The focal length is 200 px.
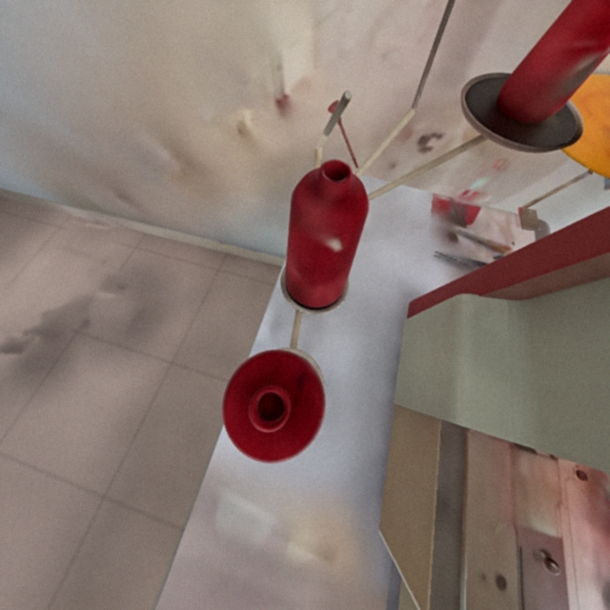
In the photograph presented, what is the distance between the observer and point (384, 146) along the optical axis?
269mm

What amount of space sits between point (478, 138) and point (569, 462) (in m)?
0.375

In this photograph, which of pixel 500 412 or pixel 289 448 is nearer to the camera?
pixel 289 448

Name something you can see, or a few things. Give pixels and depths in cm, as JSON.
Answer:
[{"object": "red thread cone", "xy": [587, 19], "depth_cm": 17.3}, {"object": "dark red thread spool", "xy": [312, 253], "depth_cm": 14.6}]

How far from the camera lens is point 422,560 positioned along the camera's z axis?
0.173 m

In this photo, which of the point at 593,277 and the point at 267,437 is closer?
the point at 267,437

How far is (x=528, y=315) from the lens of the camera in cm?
18.8

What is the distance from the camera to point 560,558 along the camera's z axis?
0.166 m

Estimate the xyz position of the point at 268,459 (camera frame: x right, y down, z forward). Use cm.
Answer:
(-1.8, 7.7, 9.9)

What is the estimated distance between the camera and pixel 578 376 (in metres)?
0.145

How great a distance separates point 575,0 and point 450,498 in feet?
1.508

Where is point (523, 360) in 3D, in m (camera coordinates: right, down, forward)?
(0.196, 0.050, 0.179)

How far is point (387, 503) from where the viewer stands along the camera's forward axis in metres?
0.244

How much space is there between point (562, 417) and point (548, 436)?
17 mm

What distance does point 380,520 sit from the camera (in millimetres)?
247

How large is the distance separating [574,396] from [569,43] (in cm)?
31.4

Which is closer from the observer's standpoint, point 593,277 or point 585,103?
point 593,277

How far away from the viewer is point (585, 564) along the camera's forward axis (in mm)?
165
